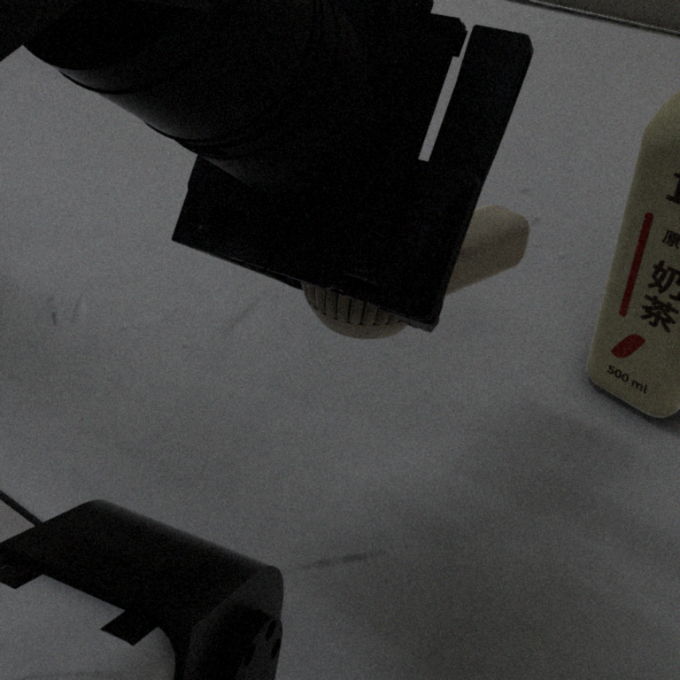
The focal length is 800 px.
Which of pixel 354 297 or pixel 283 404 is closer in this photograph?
pixel 354 297

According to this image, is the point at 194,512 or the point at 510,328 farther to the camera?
the point at 510,328

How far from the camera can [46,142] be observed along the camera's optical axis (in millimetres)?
703

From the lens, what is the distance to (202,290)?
0.55 meters

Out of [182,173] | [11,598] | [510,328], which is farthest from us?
[182,173]

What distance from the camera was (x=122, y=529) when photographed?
0.25 m

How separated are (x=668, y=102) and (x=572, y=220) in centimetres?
23.1

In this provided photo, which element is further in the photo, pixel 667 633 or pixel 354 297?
pixel 667 633

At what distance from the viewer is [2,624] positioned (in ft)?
0.66

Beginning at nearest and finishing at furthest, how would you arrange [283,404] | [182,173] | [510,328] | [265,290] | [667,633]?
1. [667,633]
2. [283,404]
3. [510,328]
4. [265,290]
5. [182,173]

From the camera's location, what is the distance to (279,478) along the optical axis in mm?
441

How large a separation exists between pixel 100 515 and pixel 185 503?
17.7 cm

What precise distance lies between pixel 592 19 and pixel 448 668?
72.4 centimetres

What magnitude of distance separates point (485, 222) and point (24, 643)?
0.879ft

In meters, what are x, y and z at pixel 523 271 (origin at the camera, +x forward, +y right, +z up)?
(0.549, 0.127, 0.047)

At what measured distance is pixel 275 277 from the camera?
0.34 meters

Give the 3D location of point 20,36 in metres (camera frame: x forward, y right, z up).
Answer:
(0.109, -0.044, 0.041)

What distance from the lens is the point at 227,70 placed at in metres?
0.18

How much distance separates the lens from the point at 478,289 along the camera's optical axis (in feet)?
1.77

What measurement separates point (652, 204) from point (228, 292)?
0.944 ft

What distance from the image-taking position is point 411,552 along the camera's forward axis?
1.329ft

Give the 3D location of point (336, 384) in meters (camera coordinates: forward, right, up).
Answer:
(0.487, -0.002, -0.027)

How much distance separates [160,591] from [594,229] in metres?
0.45
